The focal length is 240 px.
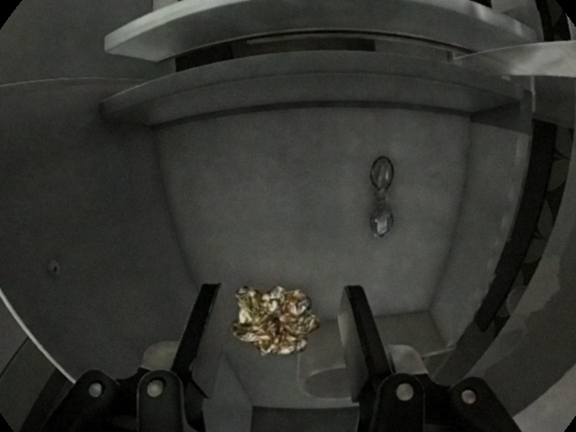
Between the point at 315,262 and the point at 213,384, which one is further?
the point at 315,262

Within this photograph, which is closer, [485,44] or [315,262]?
[485,44]

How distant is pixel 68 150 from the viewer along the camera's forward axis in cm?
10.6

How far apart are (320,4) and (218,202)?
19.8 centimetres

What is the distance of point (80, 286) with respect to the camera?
11.4 cm

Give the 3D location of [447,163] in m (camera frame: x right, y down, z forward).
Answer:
(0.161, -0.054, 0.201)

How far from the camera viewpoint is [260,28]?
147 millimetres

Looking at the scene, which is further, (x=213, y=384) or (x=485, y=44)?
(x=485, y=44)

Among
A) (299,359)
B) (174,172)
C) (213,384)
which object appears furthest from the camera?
(299,359)

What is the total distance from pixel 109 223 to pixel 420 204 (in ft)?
0.94

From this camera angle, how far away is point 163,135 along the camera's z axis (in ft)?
0.69

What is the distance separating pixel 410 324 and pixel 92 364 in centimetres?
34.7

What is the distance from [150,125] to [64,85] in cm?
11.0

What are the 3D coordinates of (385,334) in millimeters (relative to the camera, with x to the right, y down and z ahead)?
(124, 150, 260)

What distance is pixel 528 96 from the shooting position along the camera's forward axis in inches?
3.97

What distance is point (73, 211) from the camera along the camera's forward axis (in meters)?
0.11

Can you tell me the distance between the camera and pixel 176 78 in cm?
12.2

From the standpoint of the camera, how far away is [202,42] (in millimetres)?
155

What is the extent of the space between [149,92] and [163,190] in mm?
125

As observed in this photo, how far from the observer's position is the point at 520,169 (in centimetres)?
12.7

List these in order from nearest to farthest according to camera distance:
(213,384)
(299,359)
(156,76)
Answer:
1. (213,384)
2. (156,76)
3. (299,359)

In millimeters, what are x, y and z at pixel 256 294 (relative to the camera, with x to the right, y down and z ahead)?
(-35, 86, 250)

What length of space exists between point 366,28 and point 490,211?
19.3 centimetres
